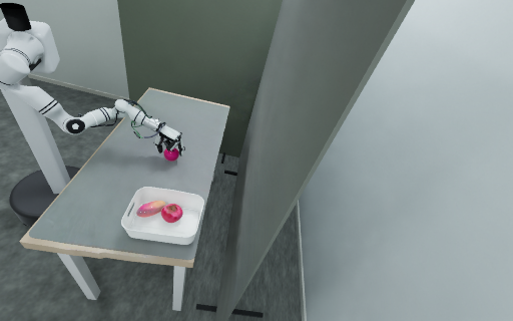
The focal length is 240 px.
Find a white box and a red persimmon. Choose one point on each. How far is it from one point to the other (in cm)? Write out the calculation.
White box: at (183, 233), depth ≈ 101.8 cm
Red persimmon: at (167, 211), depth ≈ 100.1 cm
Gap in the image plane ≈ 11.5 cm
Depth gap = 101.8 − 100.1 = 1.7 cm
Total distance = √(gap in the image plane² + depth gap²) = √(11.5² + 1.7²) = 11.6 cm
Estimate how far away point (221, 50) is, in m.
1.873
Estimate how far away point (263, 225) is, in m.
0.691
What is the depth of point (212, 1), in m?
1.658
